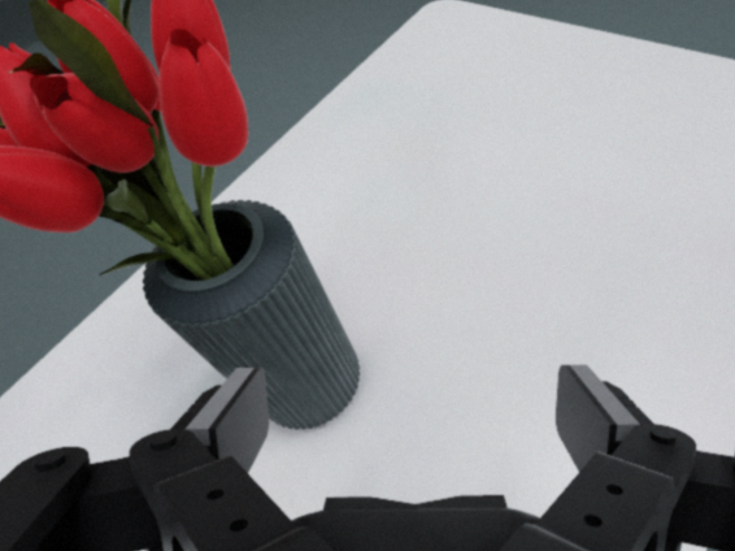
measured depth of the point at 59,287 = 168.6 cm
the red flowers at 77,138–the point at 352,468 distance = 30.6 cm
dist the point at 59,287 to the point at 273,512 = 187.6 cm
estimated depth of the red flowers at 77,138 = 20.4 cm
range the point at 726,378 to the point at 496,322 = 19.2 cm
